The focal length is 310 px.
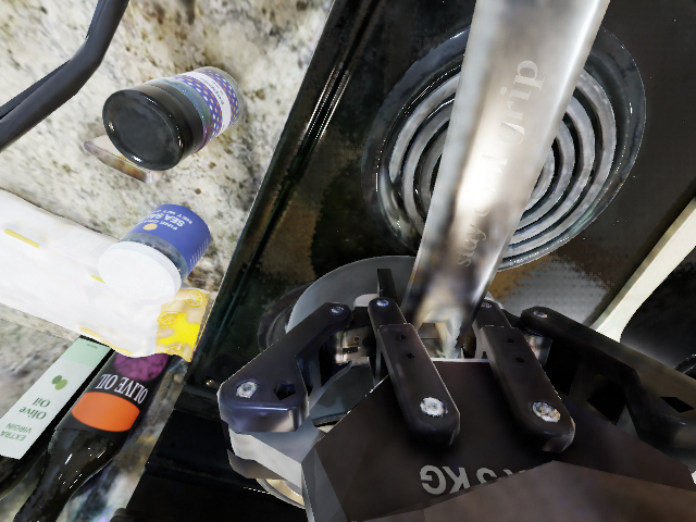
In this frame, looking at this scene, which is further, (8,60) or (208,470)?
(208,470)

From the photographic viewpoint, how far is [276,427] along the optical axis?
79 mm

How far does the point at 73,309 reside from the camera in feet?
1.103

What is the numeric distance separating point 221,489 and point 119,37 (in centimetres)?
49.4

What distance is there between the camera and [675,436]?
74 millimetres

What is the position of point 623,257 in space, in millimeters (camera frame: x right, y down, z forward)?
(236, -3, 265)

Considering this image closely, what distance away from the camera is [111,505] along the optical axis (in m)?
0.376

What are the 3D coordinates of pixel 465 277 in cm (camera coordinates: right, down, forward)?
(3.6, 0.5, 9.5)

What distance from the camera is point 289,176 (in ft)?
0.756

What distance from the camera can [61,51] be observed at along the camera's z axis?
24.2cm

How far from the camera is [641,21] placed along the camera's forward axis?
17.0 centimetres

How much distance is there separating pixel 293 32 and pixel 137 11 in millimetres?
113

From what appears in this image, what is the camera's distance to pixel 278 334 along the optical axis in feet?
1.207

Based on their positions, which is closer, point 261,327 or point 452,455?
point 452,455

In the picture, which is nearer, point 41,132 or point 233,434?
point 233,434

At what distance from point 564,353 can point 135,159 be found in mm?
232

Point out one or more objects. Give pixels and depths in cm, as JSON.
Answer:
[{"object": "blue tub", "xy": [188, 246], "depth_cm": 29.7}, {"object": "dark bottle", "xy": [111, 418], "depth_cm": 35.2}, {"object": "small spice bottle", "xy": [207, 90], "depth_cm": 20.3}]

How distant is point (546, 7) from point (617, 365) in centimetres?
9.7
